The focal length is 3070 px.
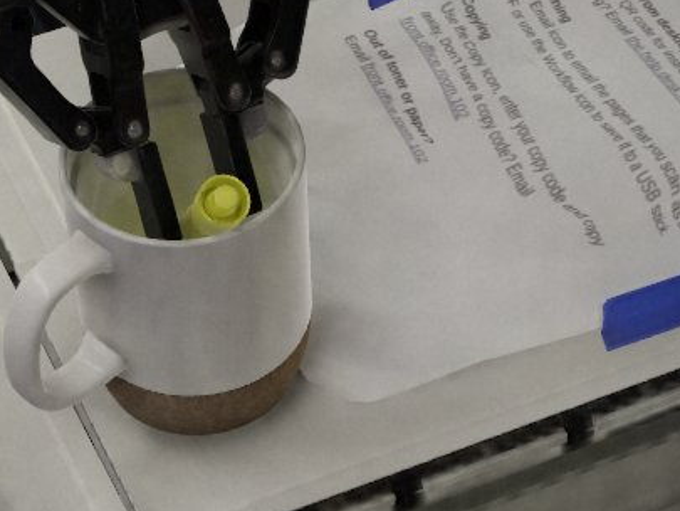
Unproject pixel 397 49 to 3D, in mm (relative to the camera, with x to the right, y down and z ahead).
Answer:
(24, -87, 1293)

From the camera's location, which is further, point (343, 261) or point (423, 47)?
point (423, 47)

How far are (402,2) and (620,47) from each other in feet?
0.316

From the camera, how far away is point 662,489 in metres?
1.249

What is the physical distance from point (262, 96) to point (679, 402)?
225 millimetres

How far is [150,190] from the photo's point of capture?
1078 millimetres

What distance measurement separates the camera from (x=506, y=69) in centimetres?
128.4

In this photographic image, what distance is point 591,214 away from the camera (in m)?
1.226

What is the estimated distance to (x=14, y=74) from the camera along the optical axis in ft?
3.436

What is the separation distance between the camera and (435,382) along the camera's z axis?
3.838ft

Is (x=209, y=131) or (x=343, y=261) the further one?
(x=343, y=261)

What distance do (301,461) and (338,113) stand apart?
18.3 centimetres

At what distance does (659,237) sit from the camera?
1217mm

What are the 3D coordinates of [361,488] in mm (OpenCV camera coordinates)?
(8, 89, 1171)

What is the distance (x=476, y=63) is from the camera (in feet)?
4.222

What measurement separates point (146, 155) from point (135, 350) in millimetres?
80
